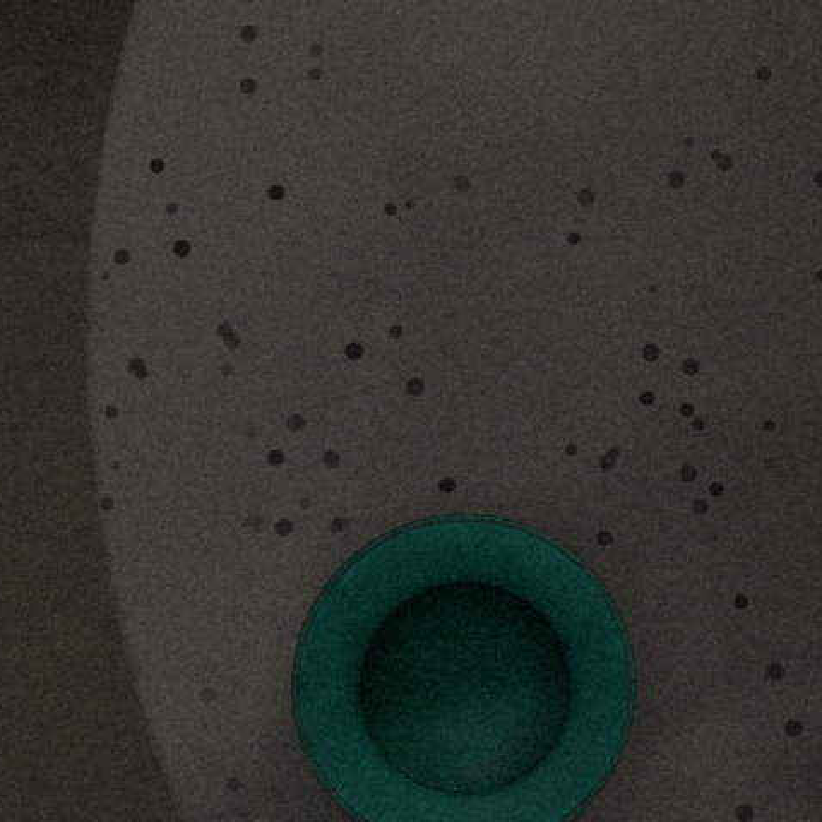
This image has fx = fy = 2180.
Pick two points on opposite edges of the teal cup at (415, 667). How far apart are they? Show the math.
Real size ≈ 4.8 cm
Edge pixels: (292, 667), (634, 667)
Apparent size = 634 − 292 = 342 px
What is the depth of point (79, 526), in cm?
95.5
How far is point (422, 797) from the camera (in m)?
0.352
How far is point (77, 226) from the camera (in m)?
0.973
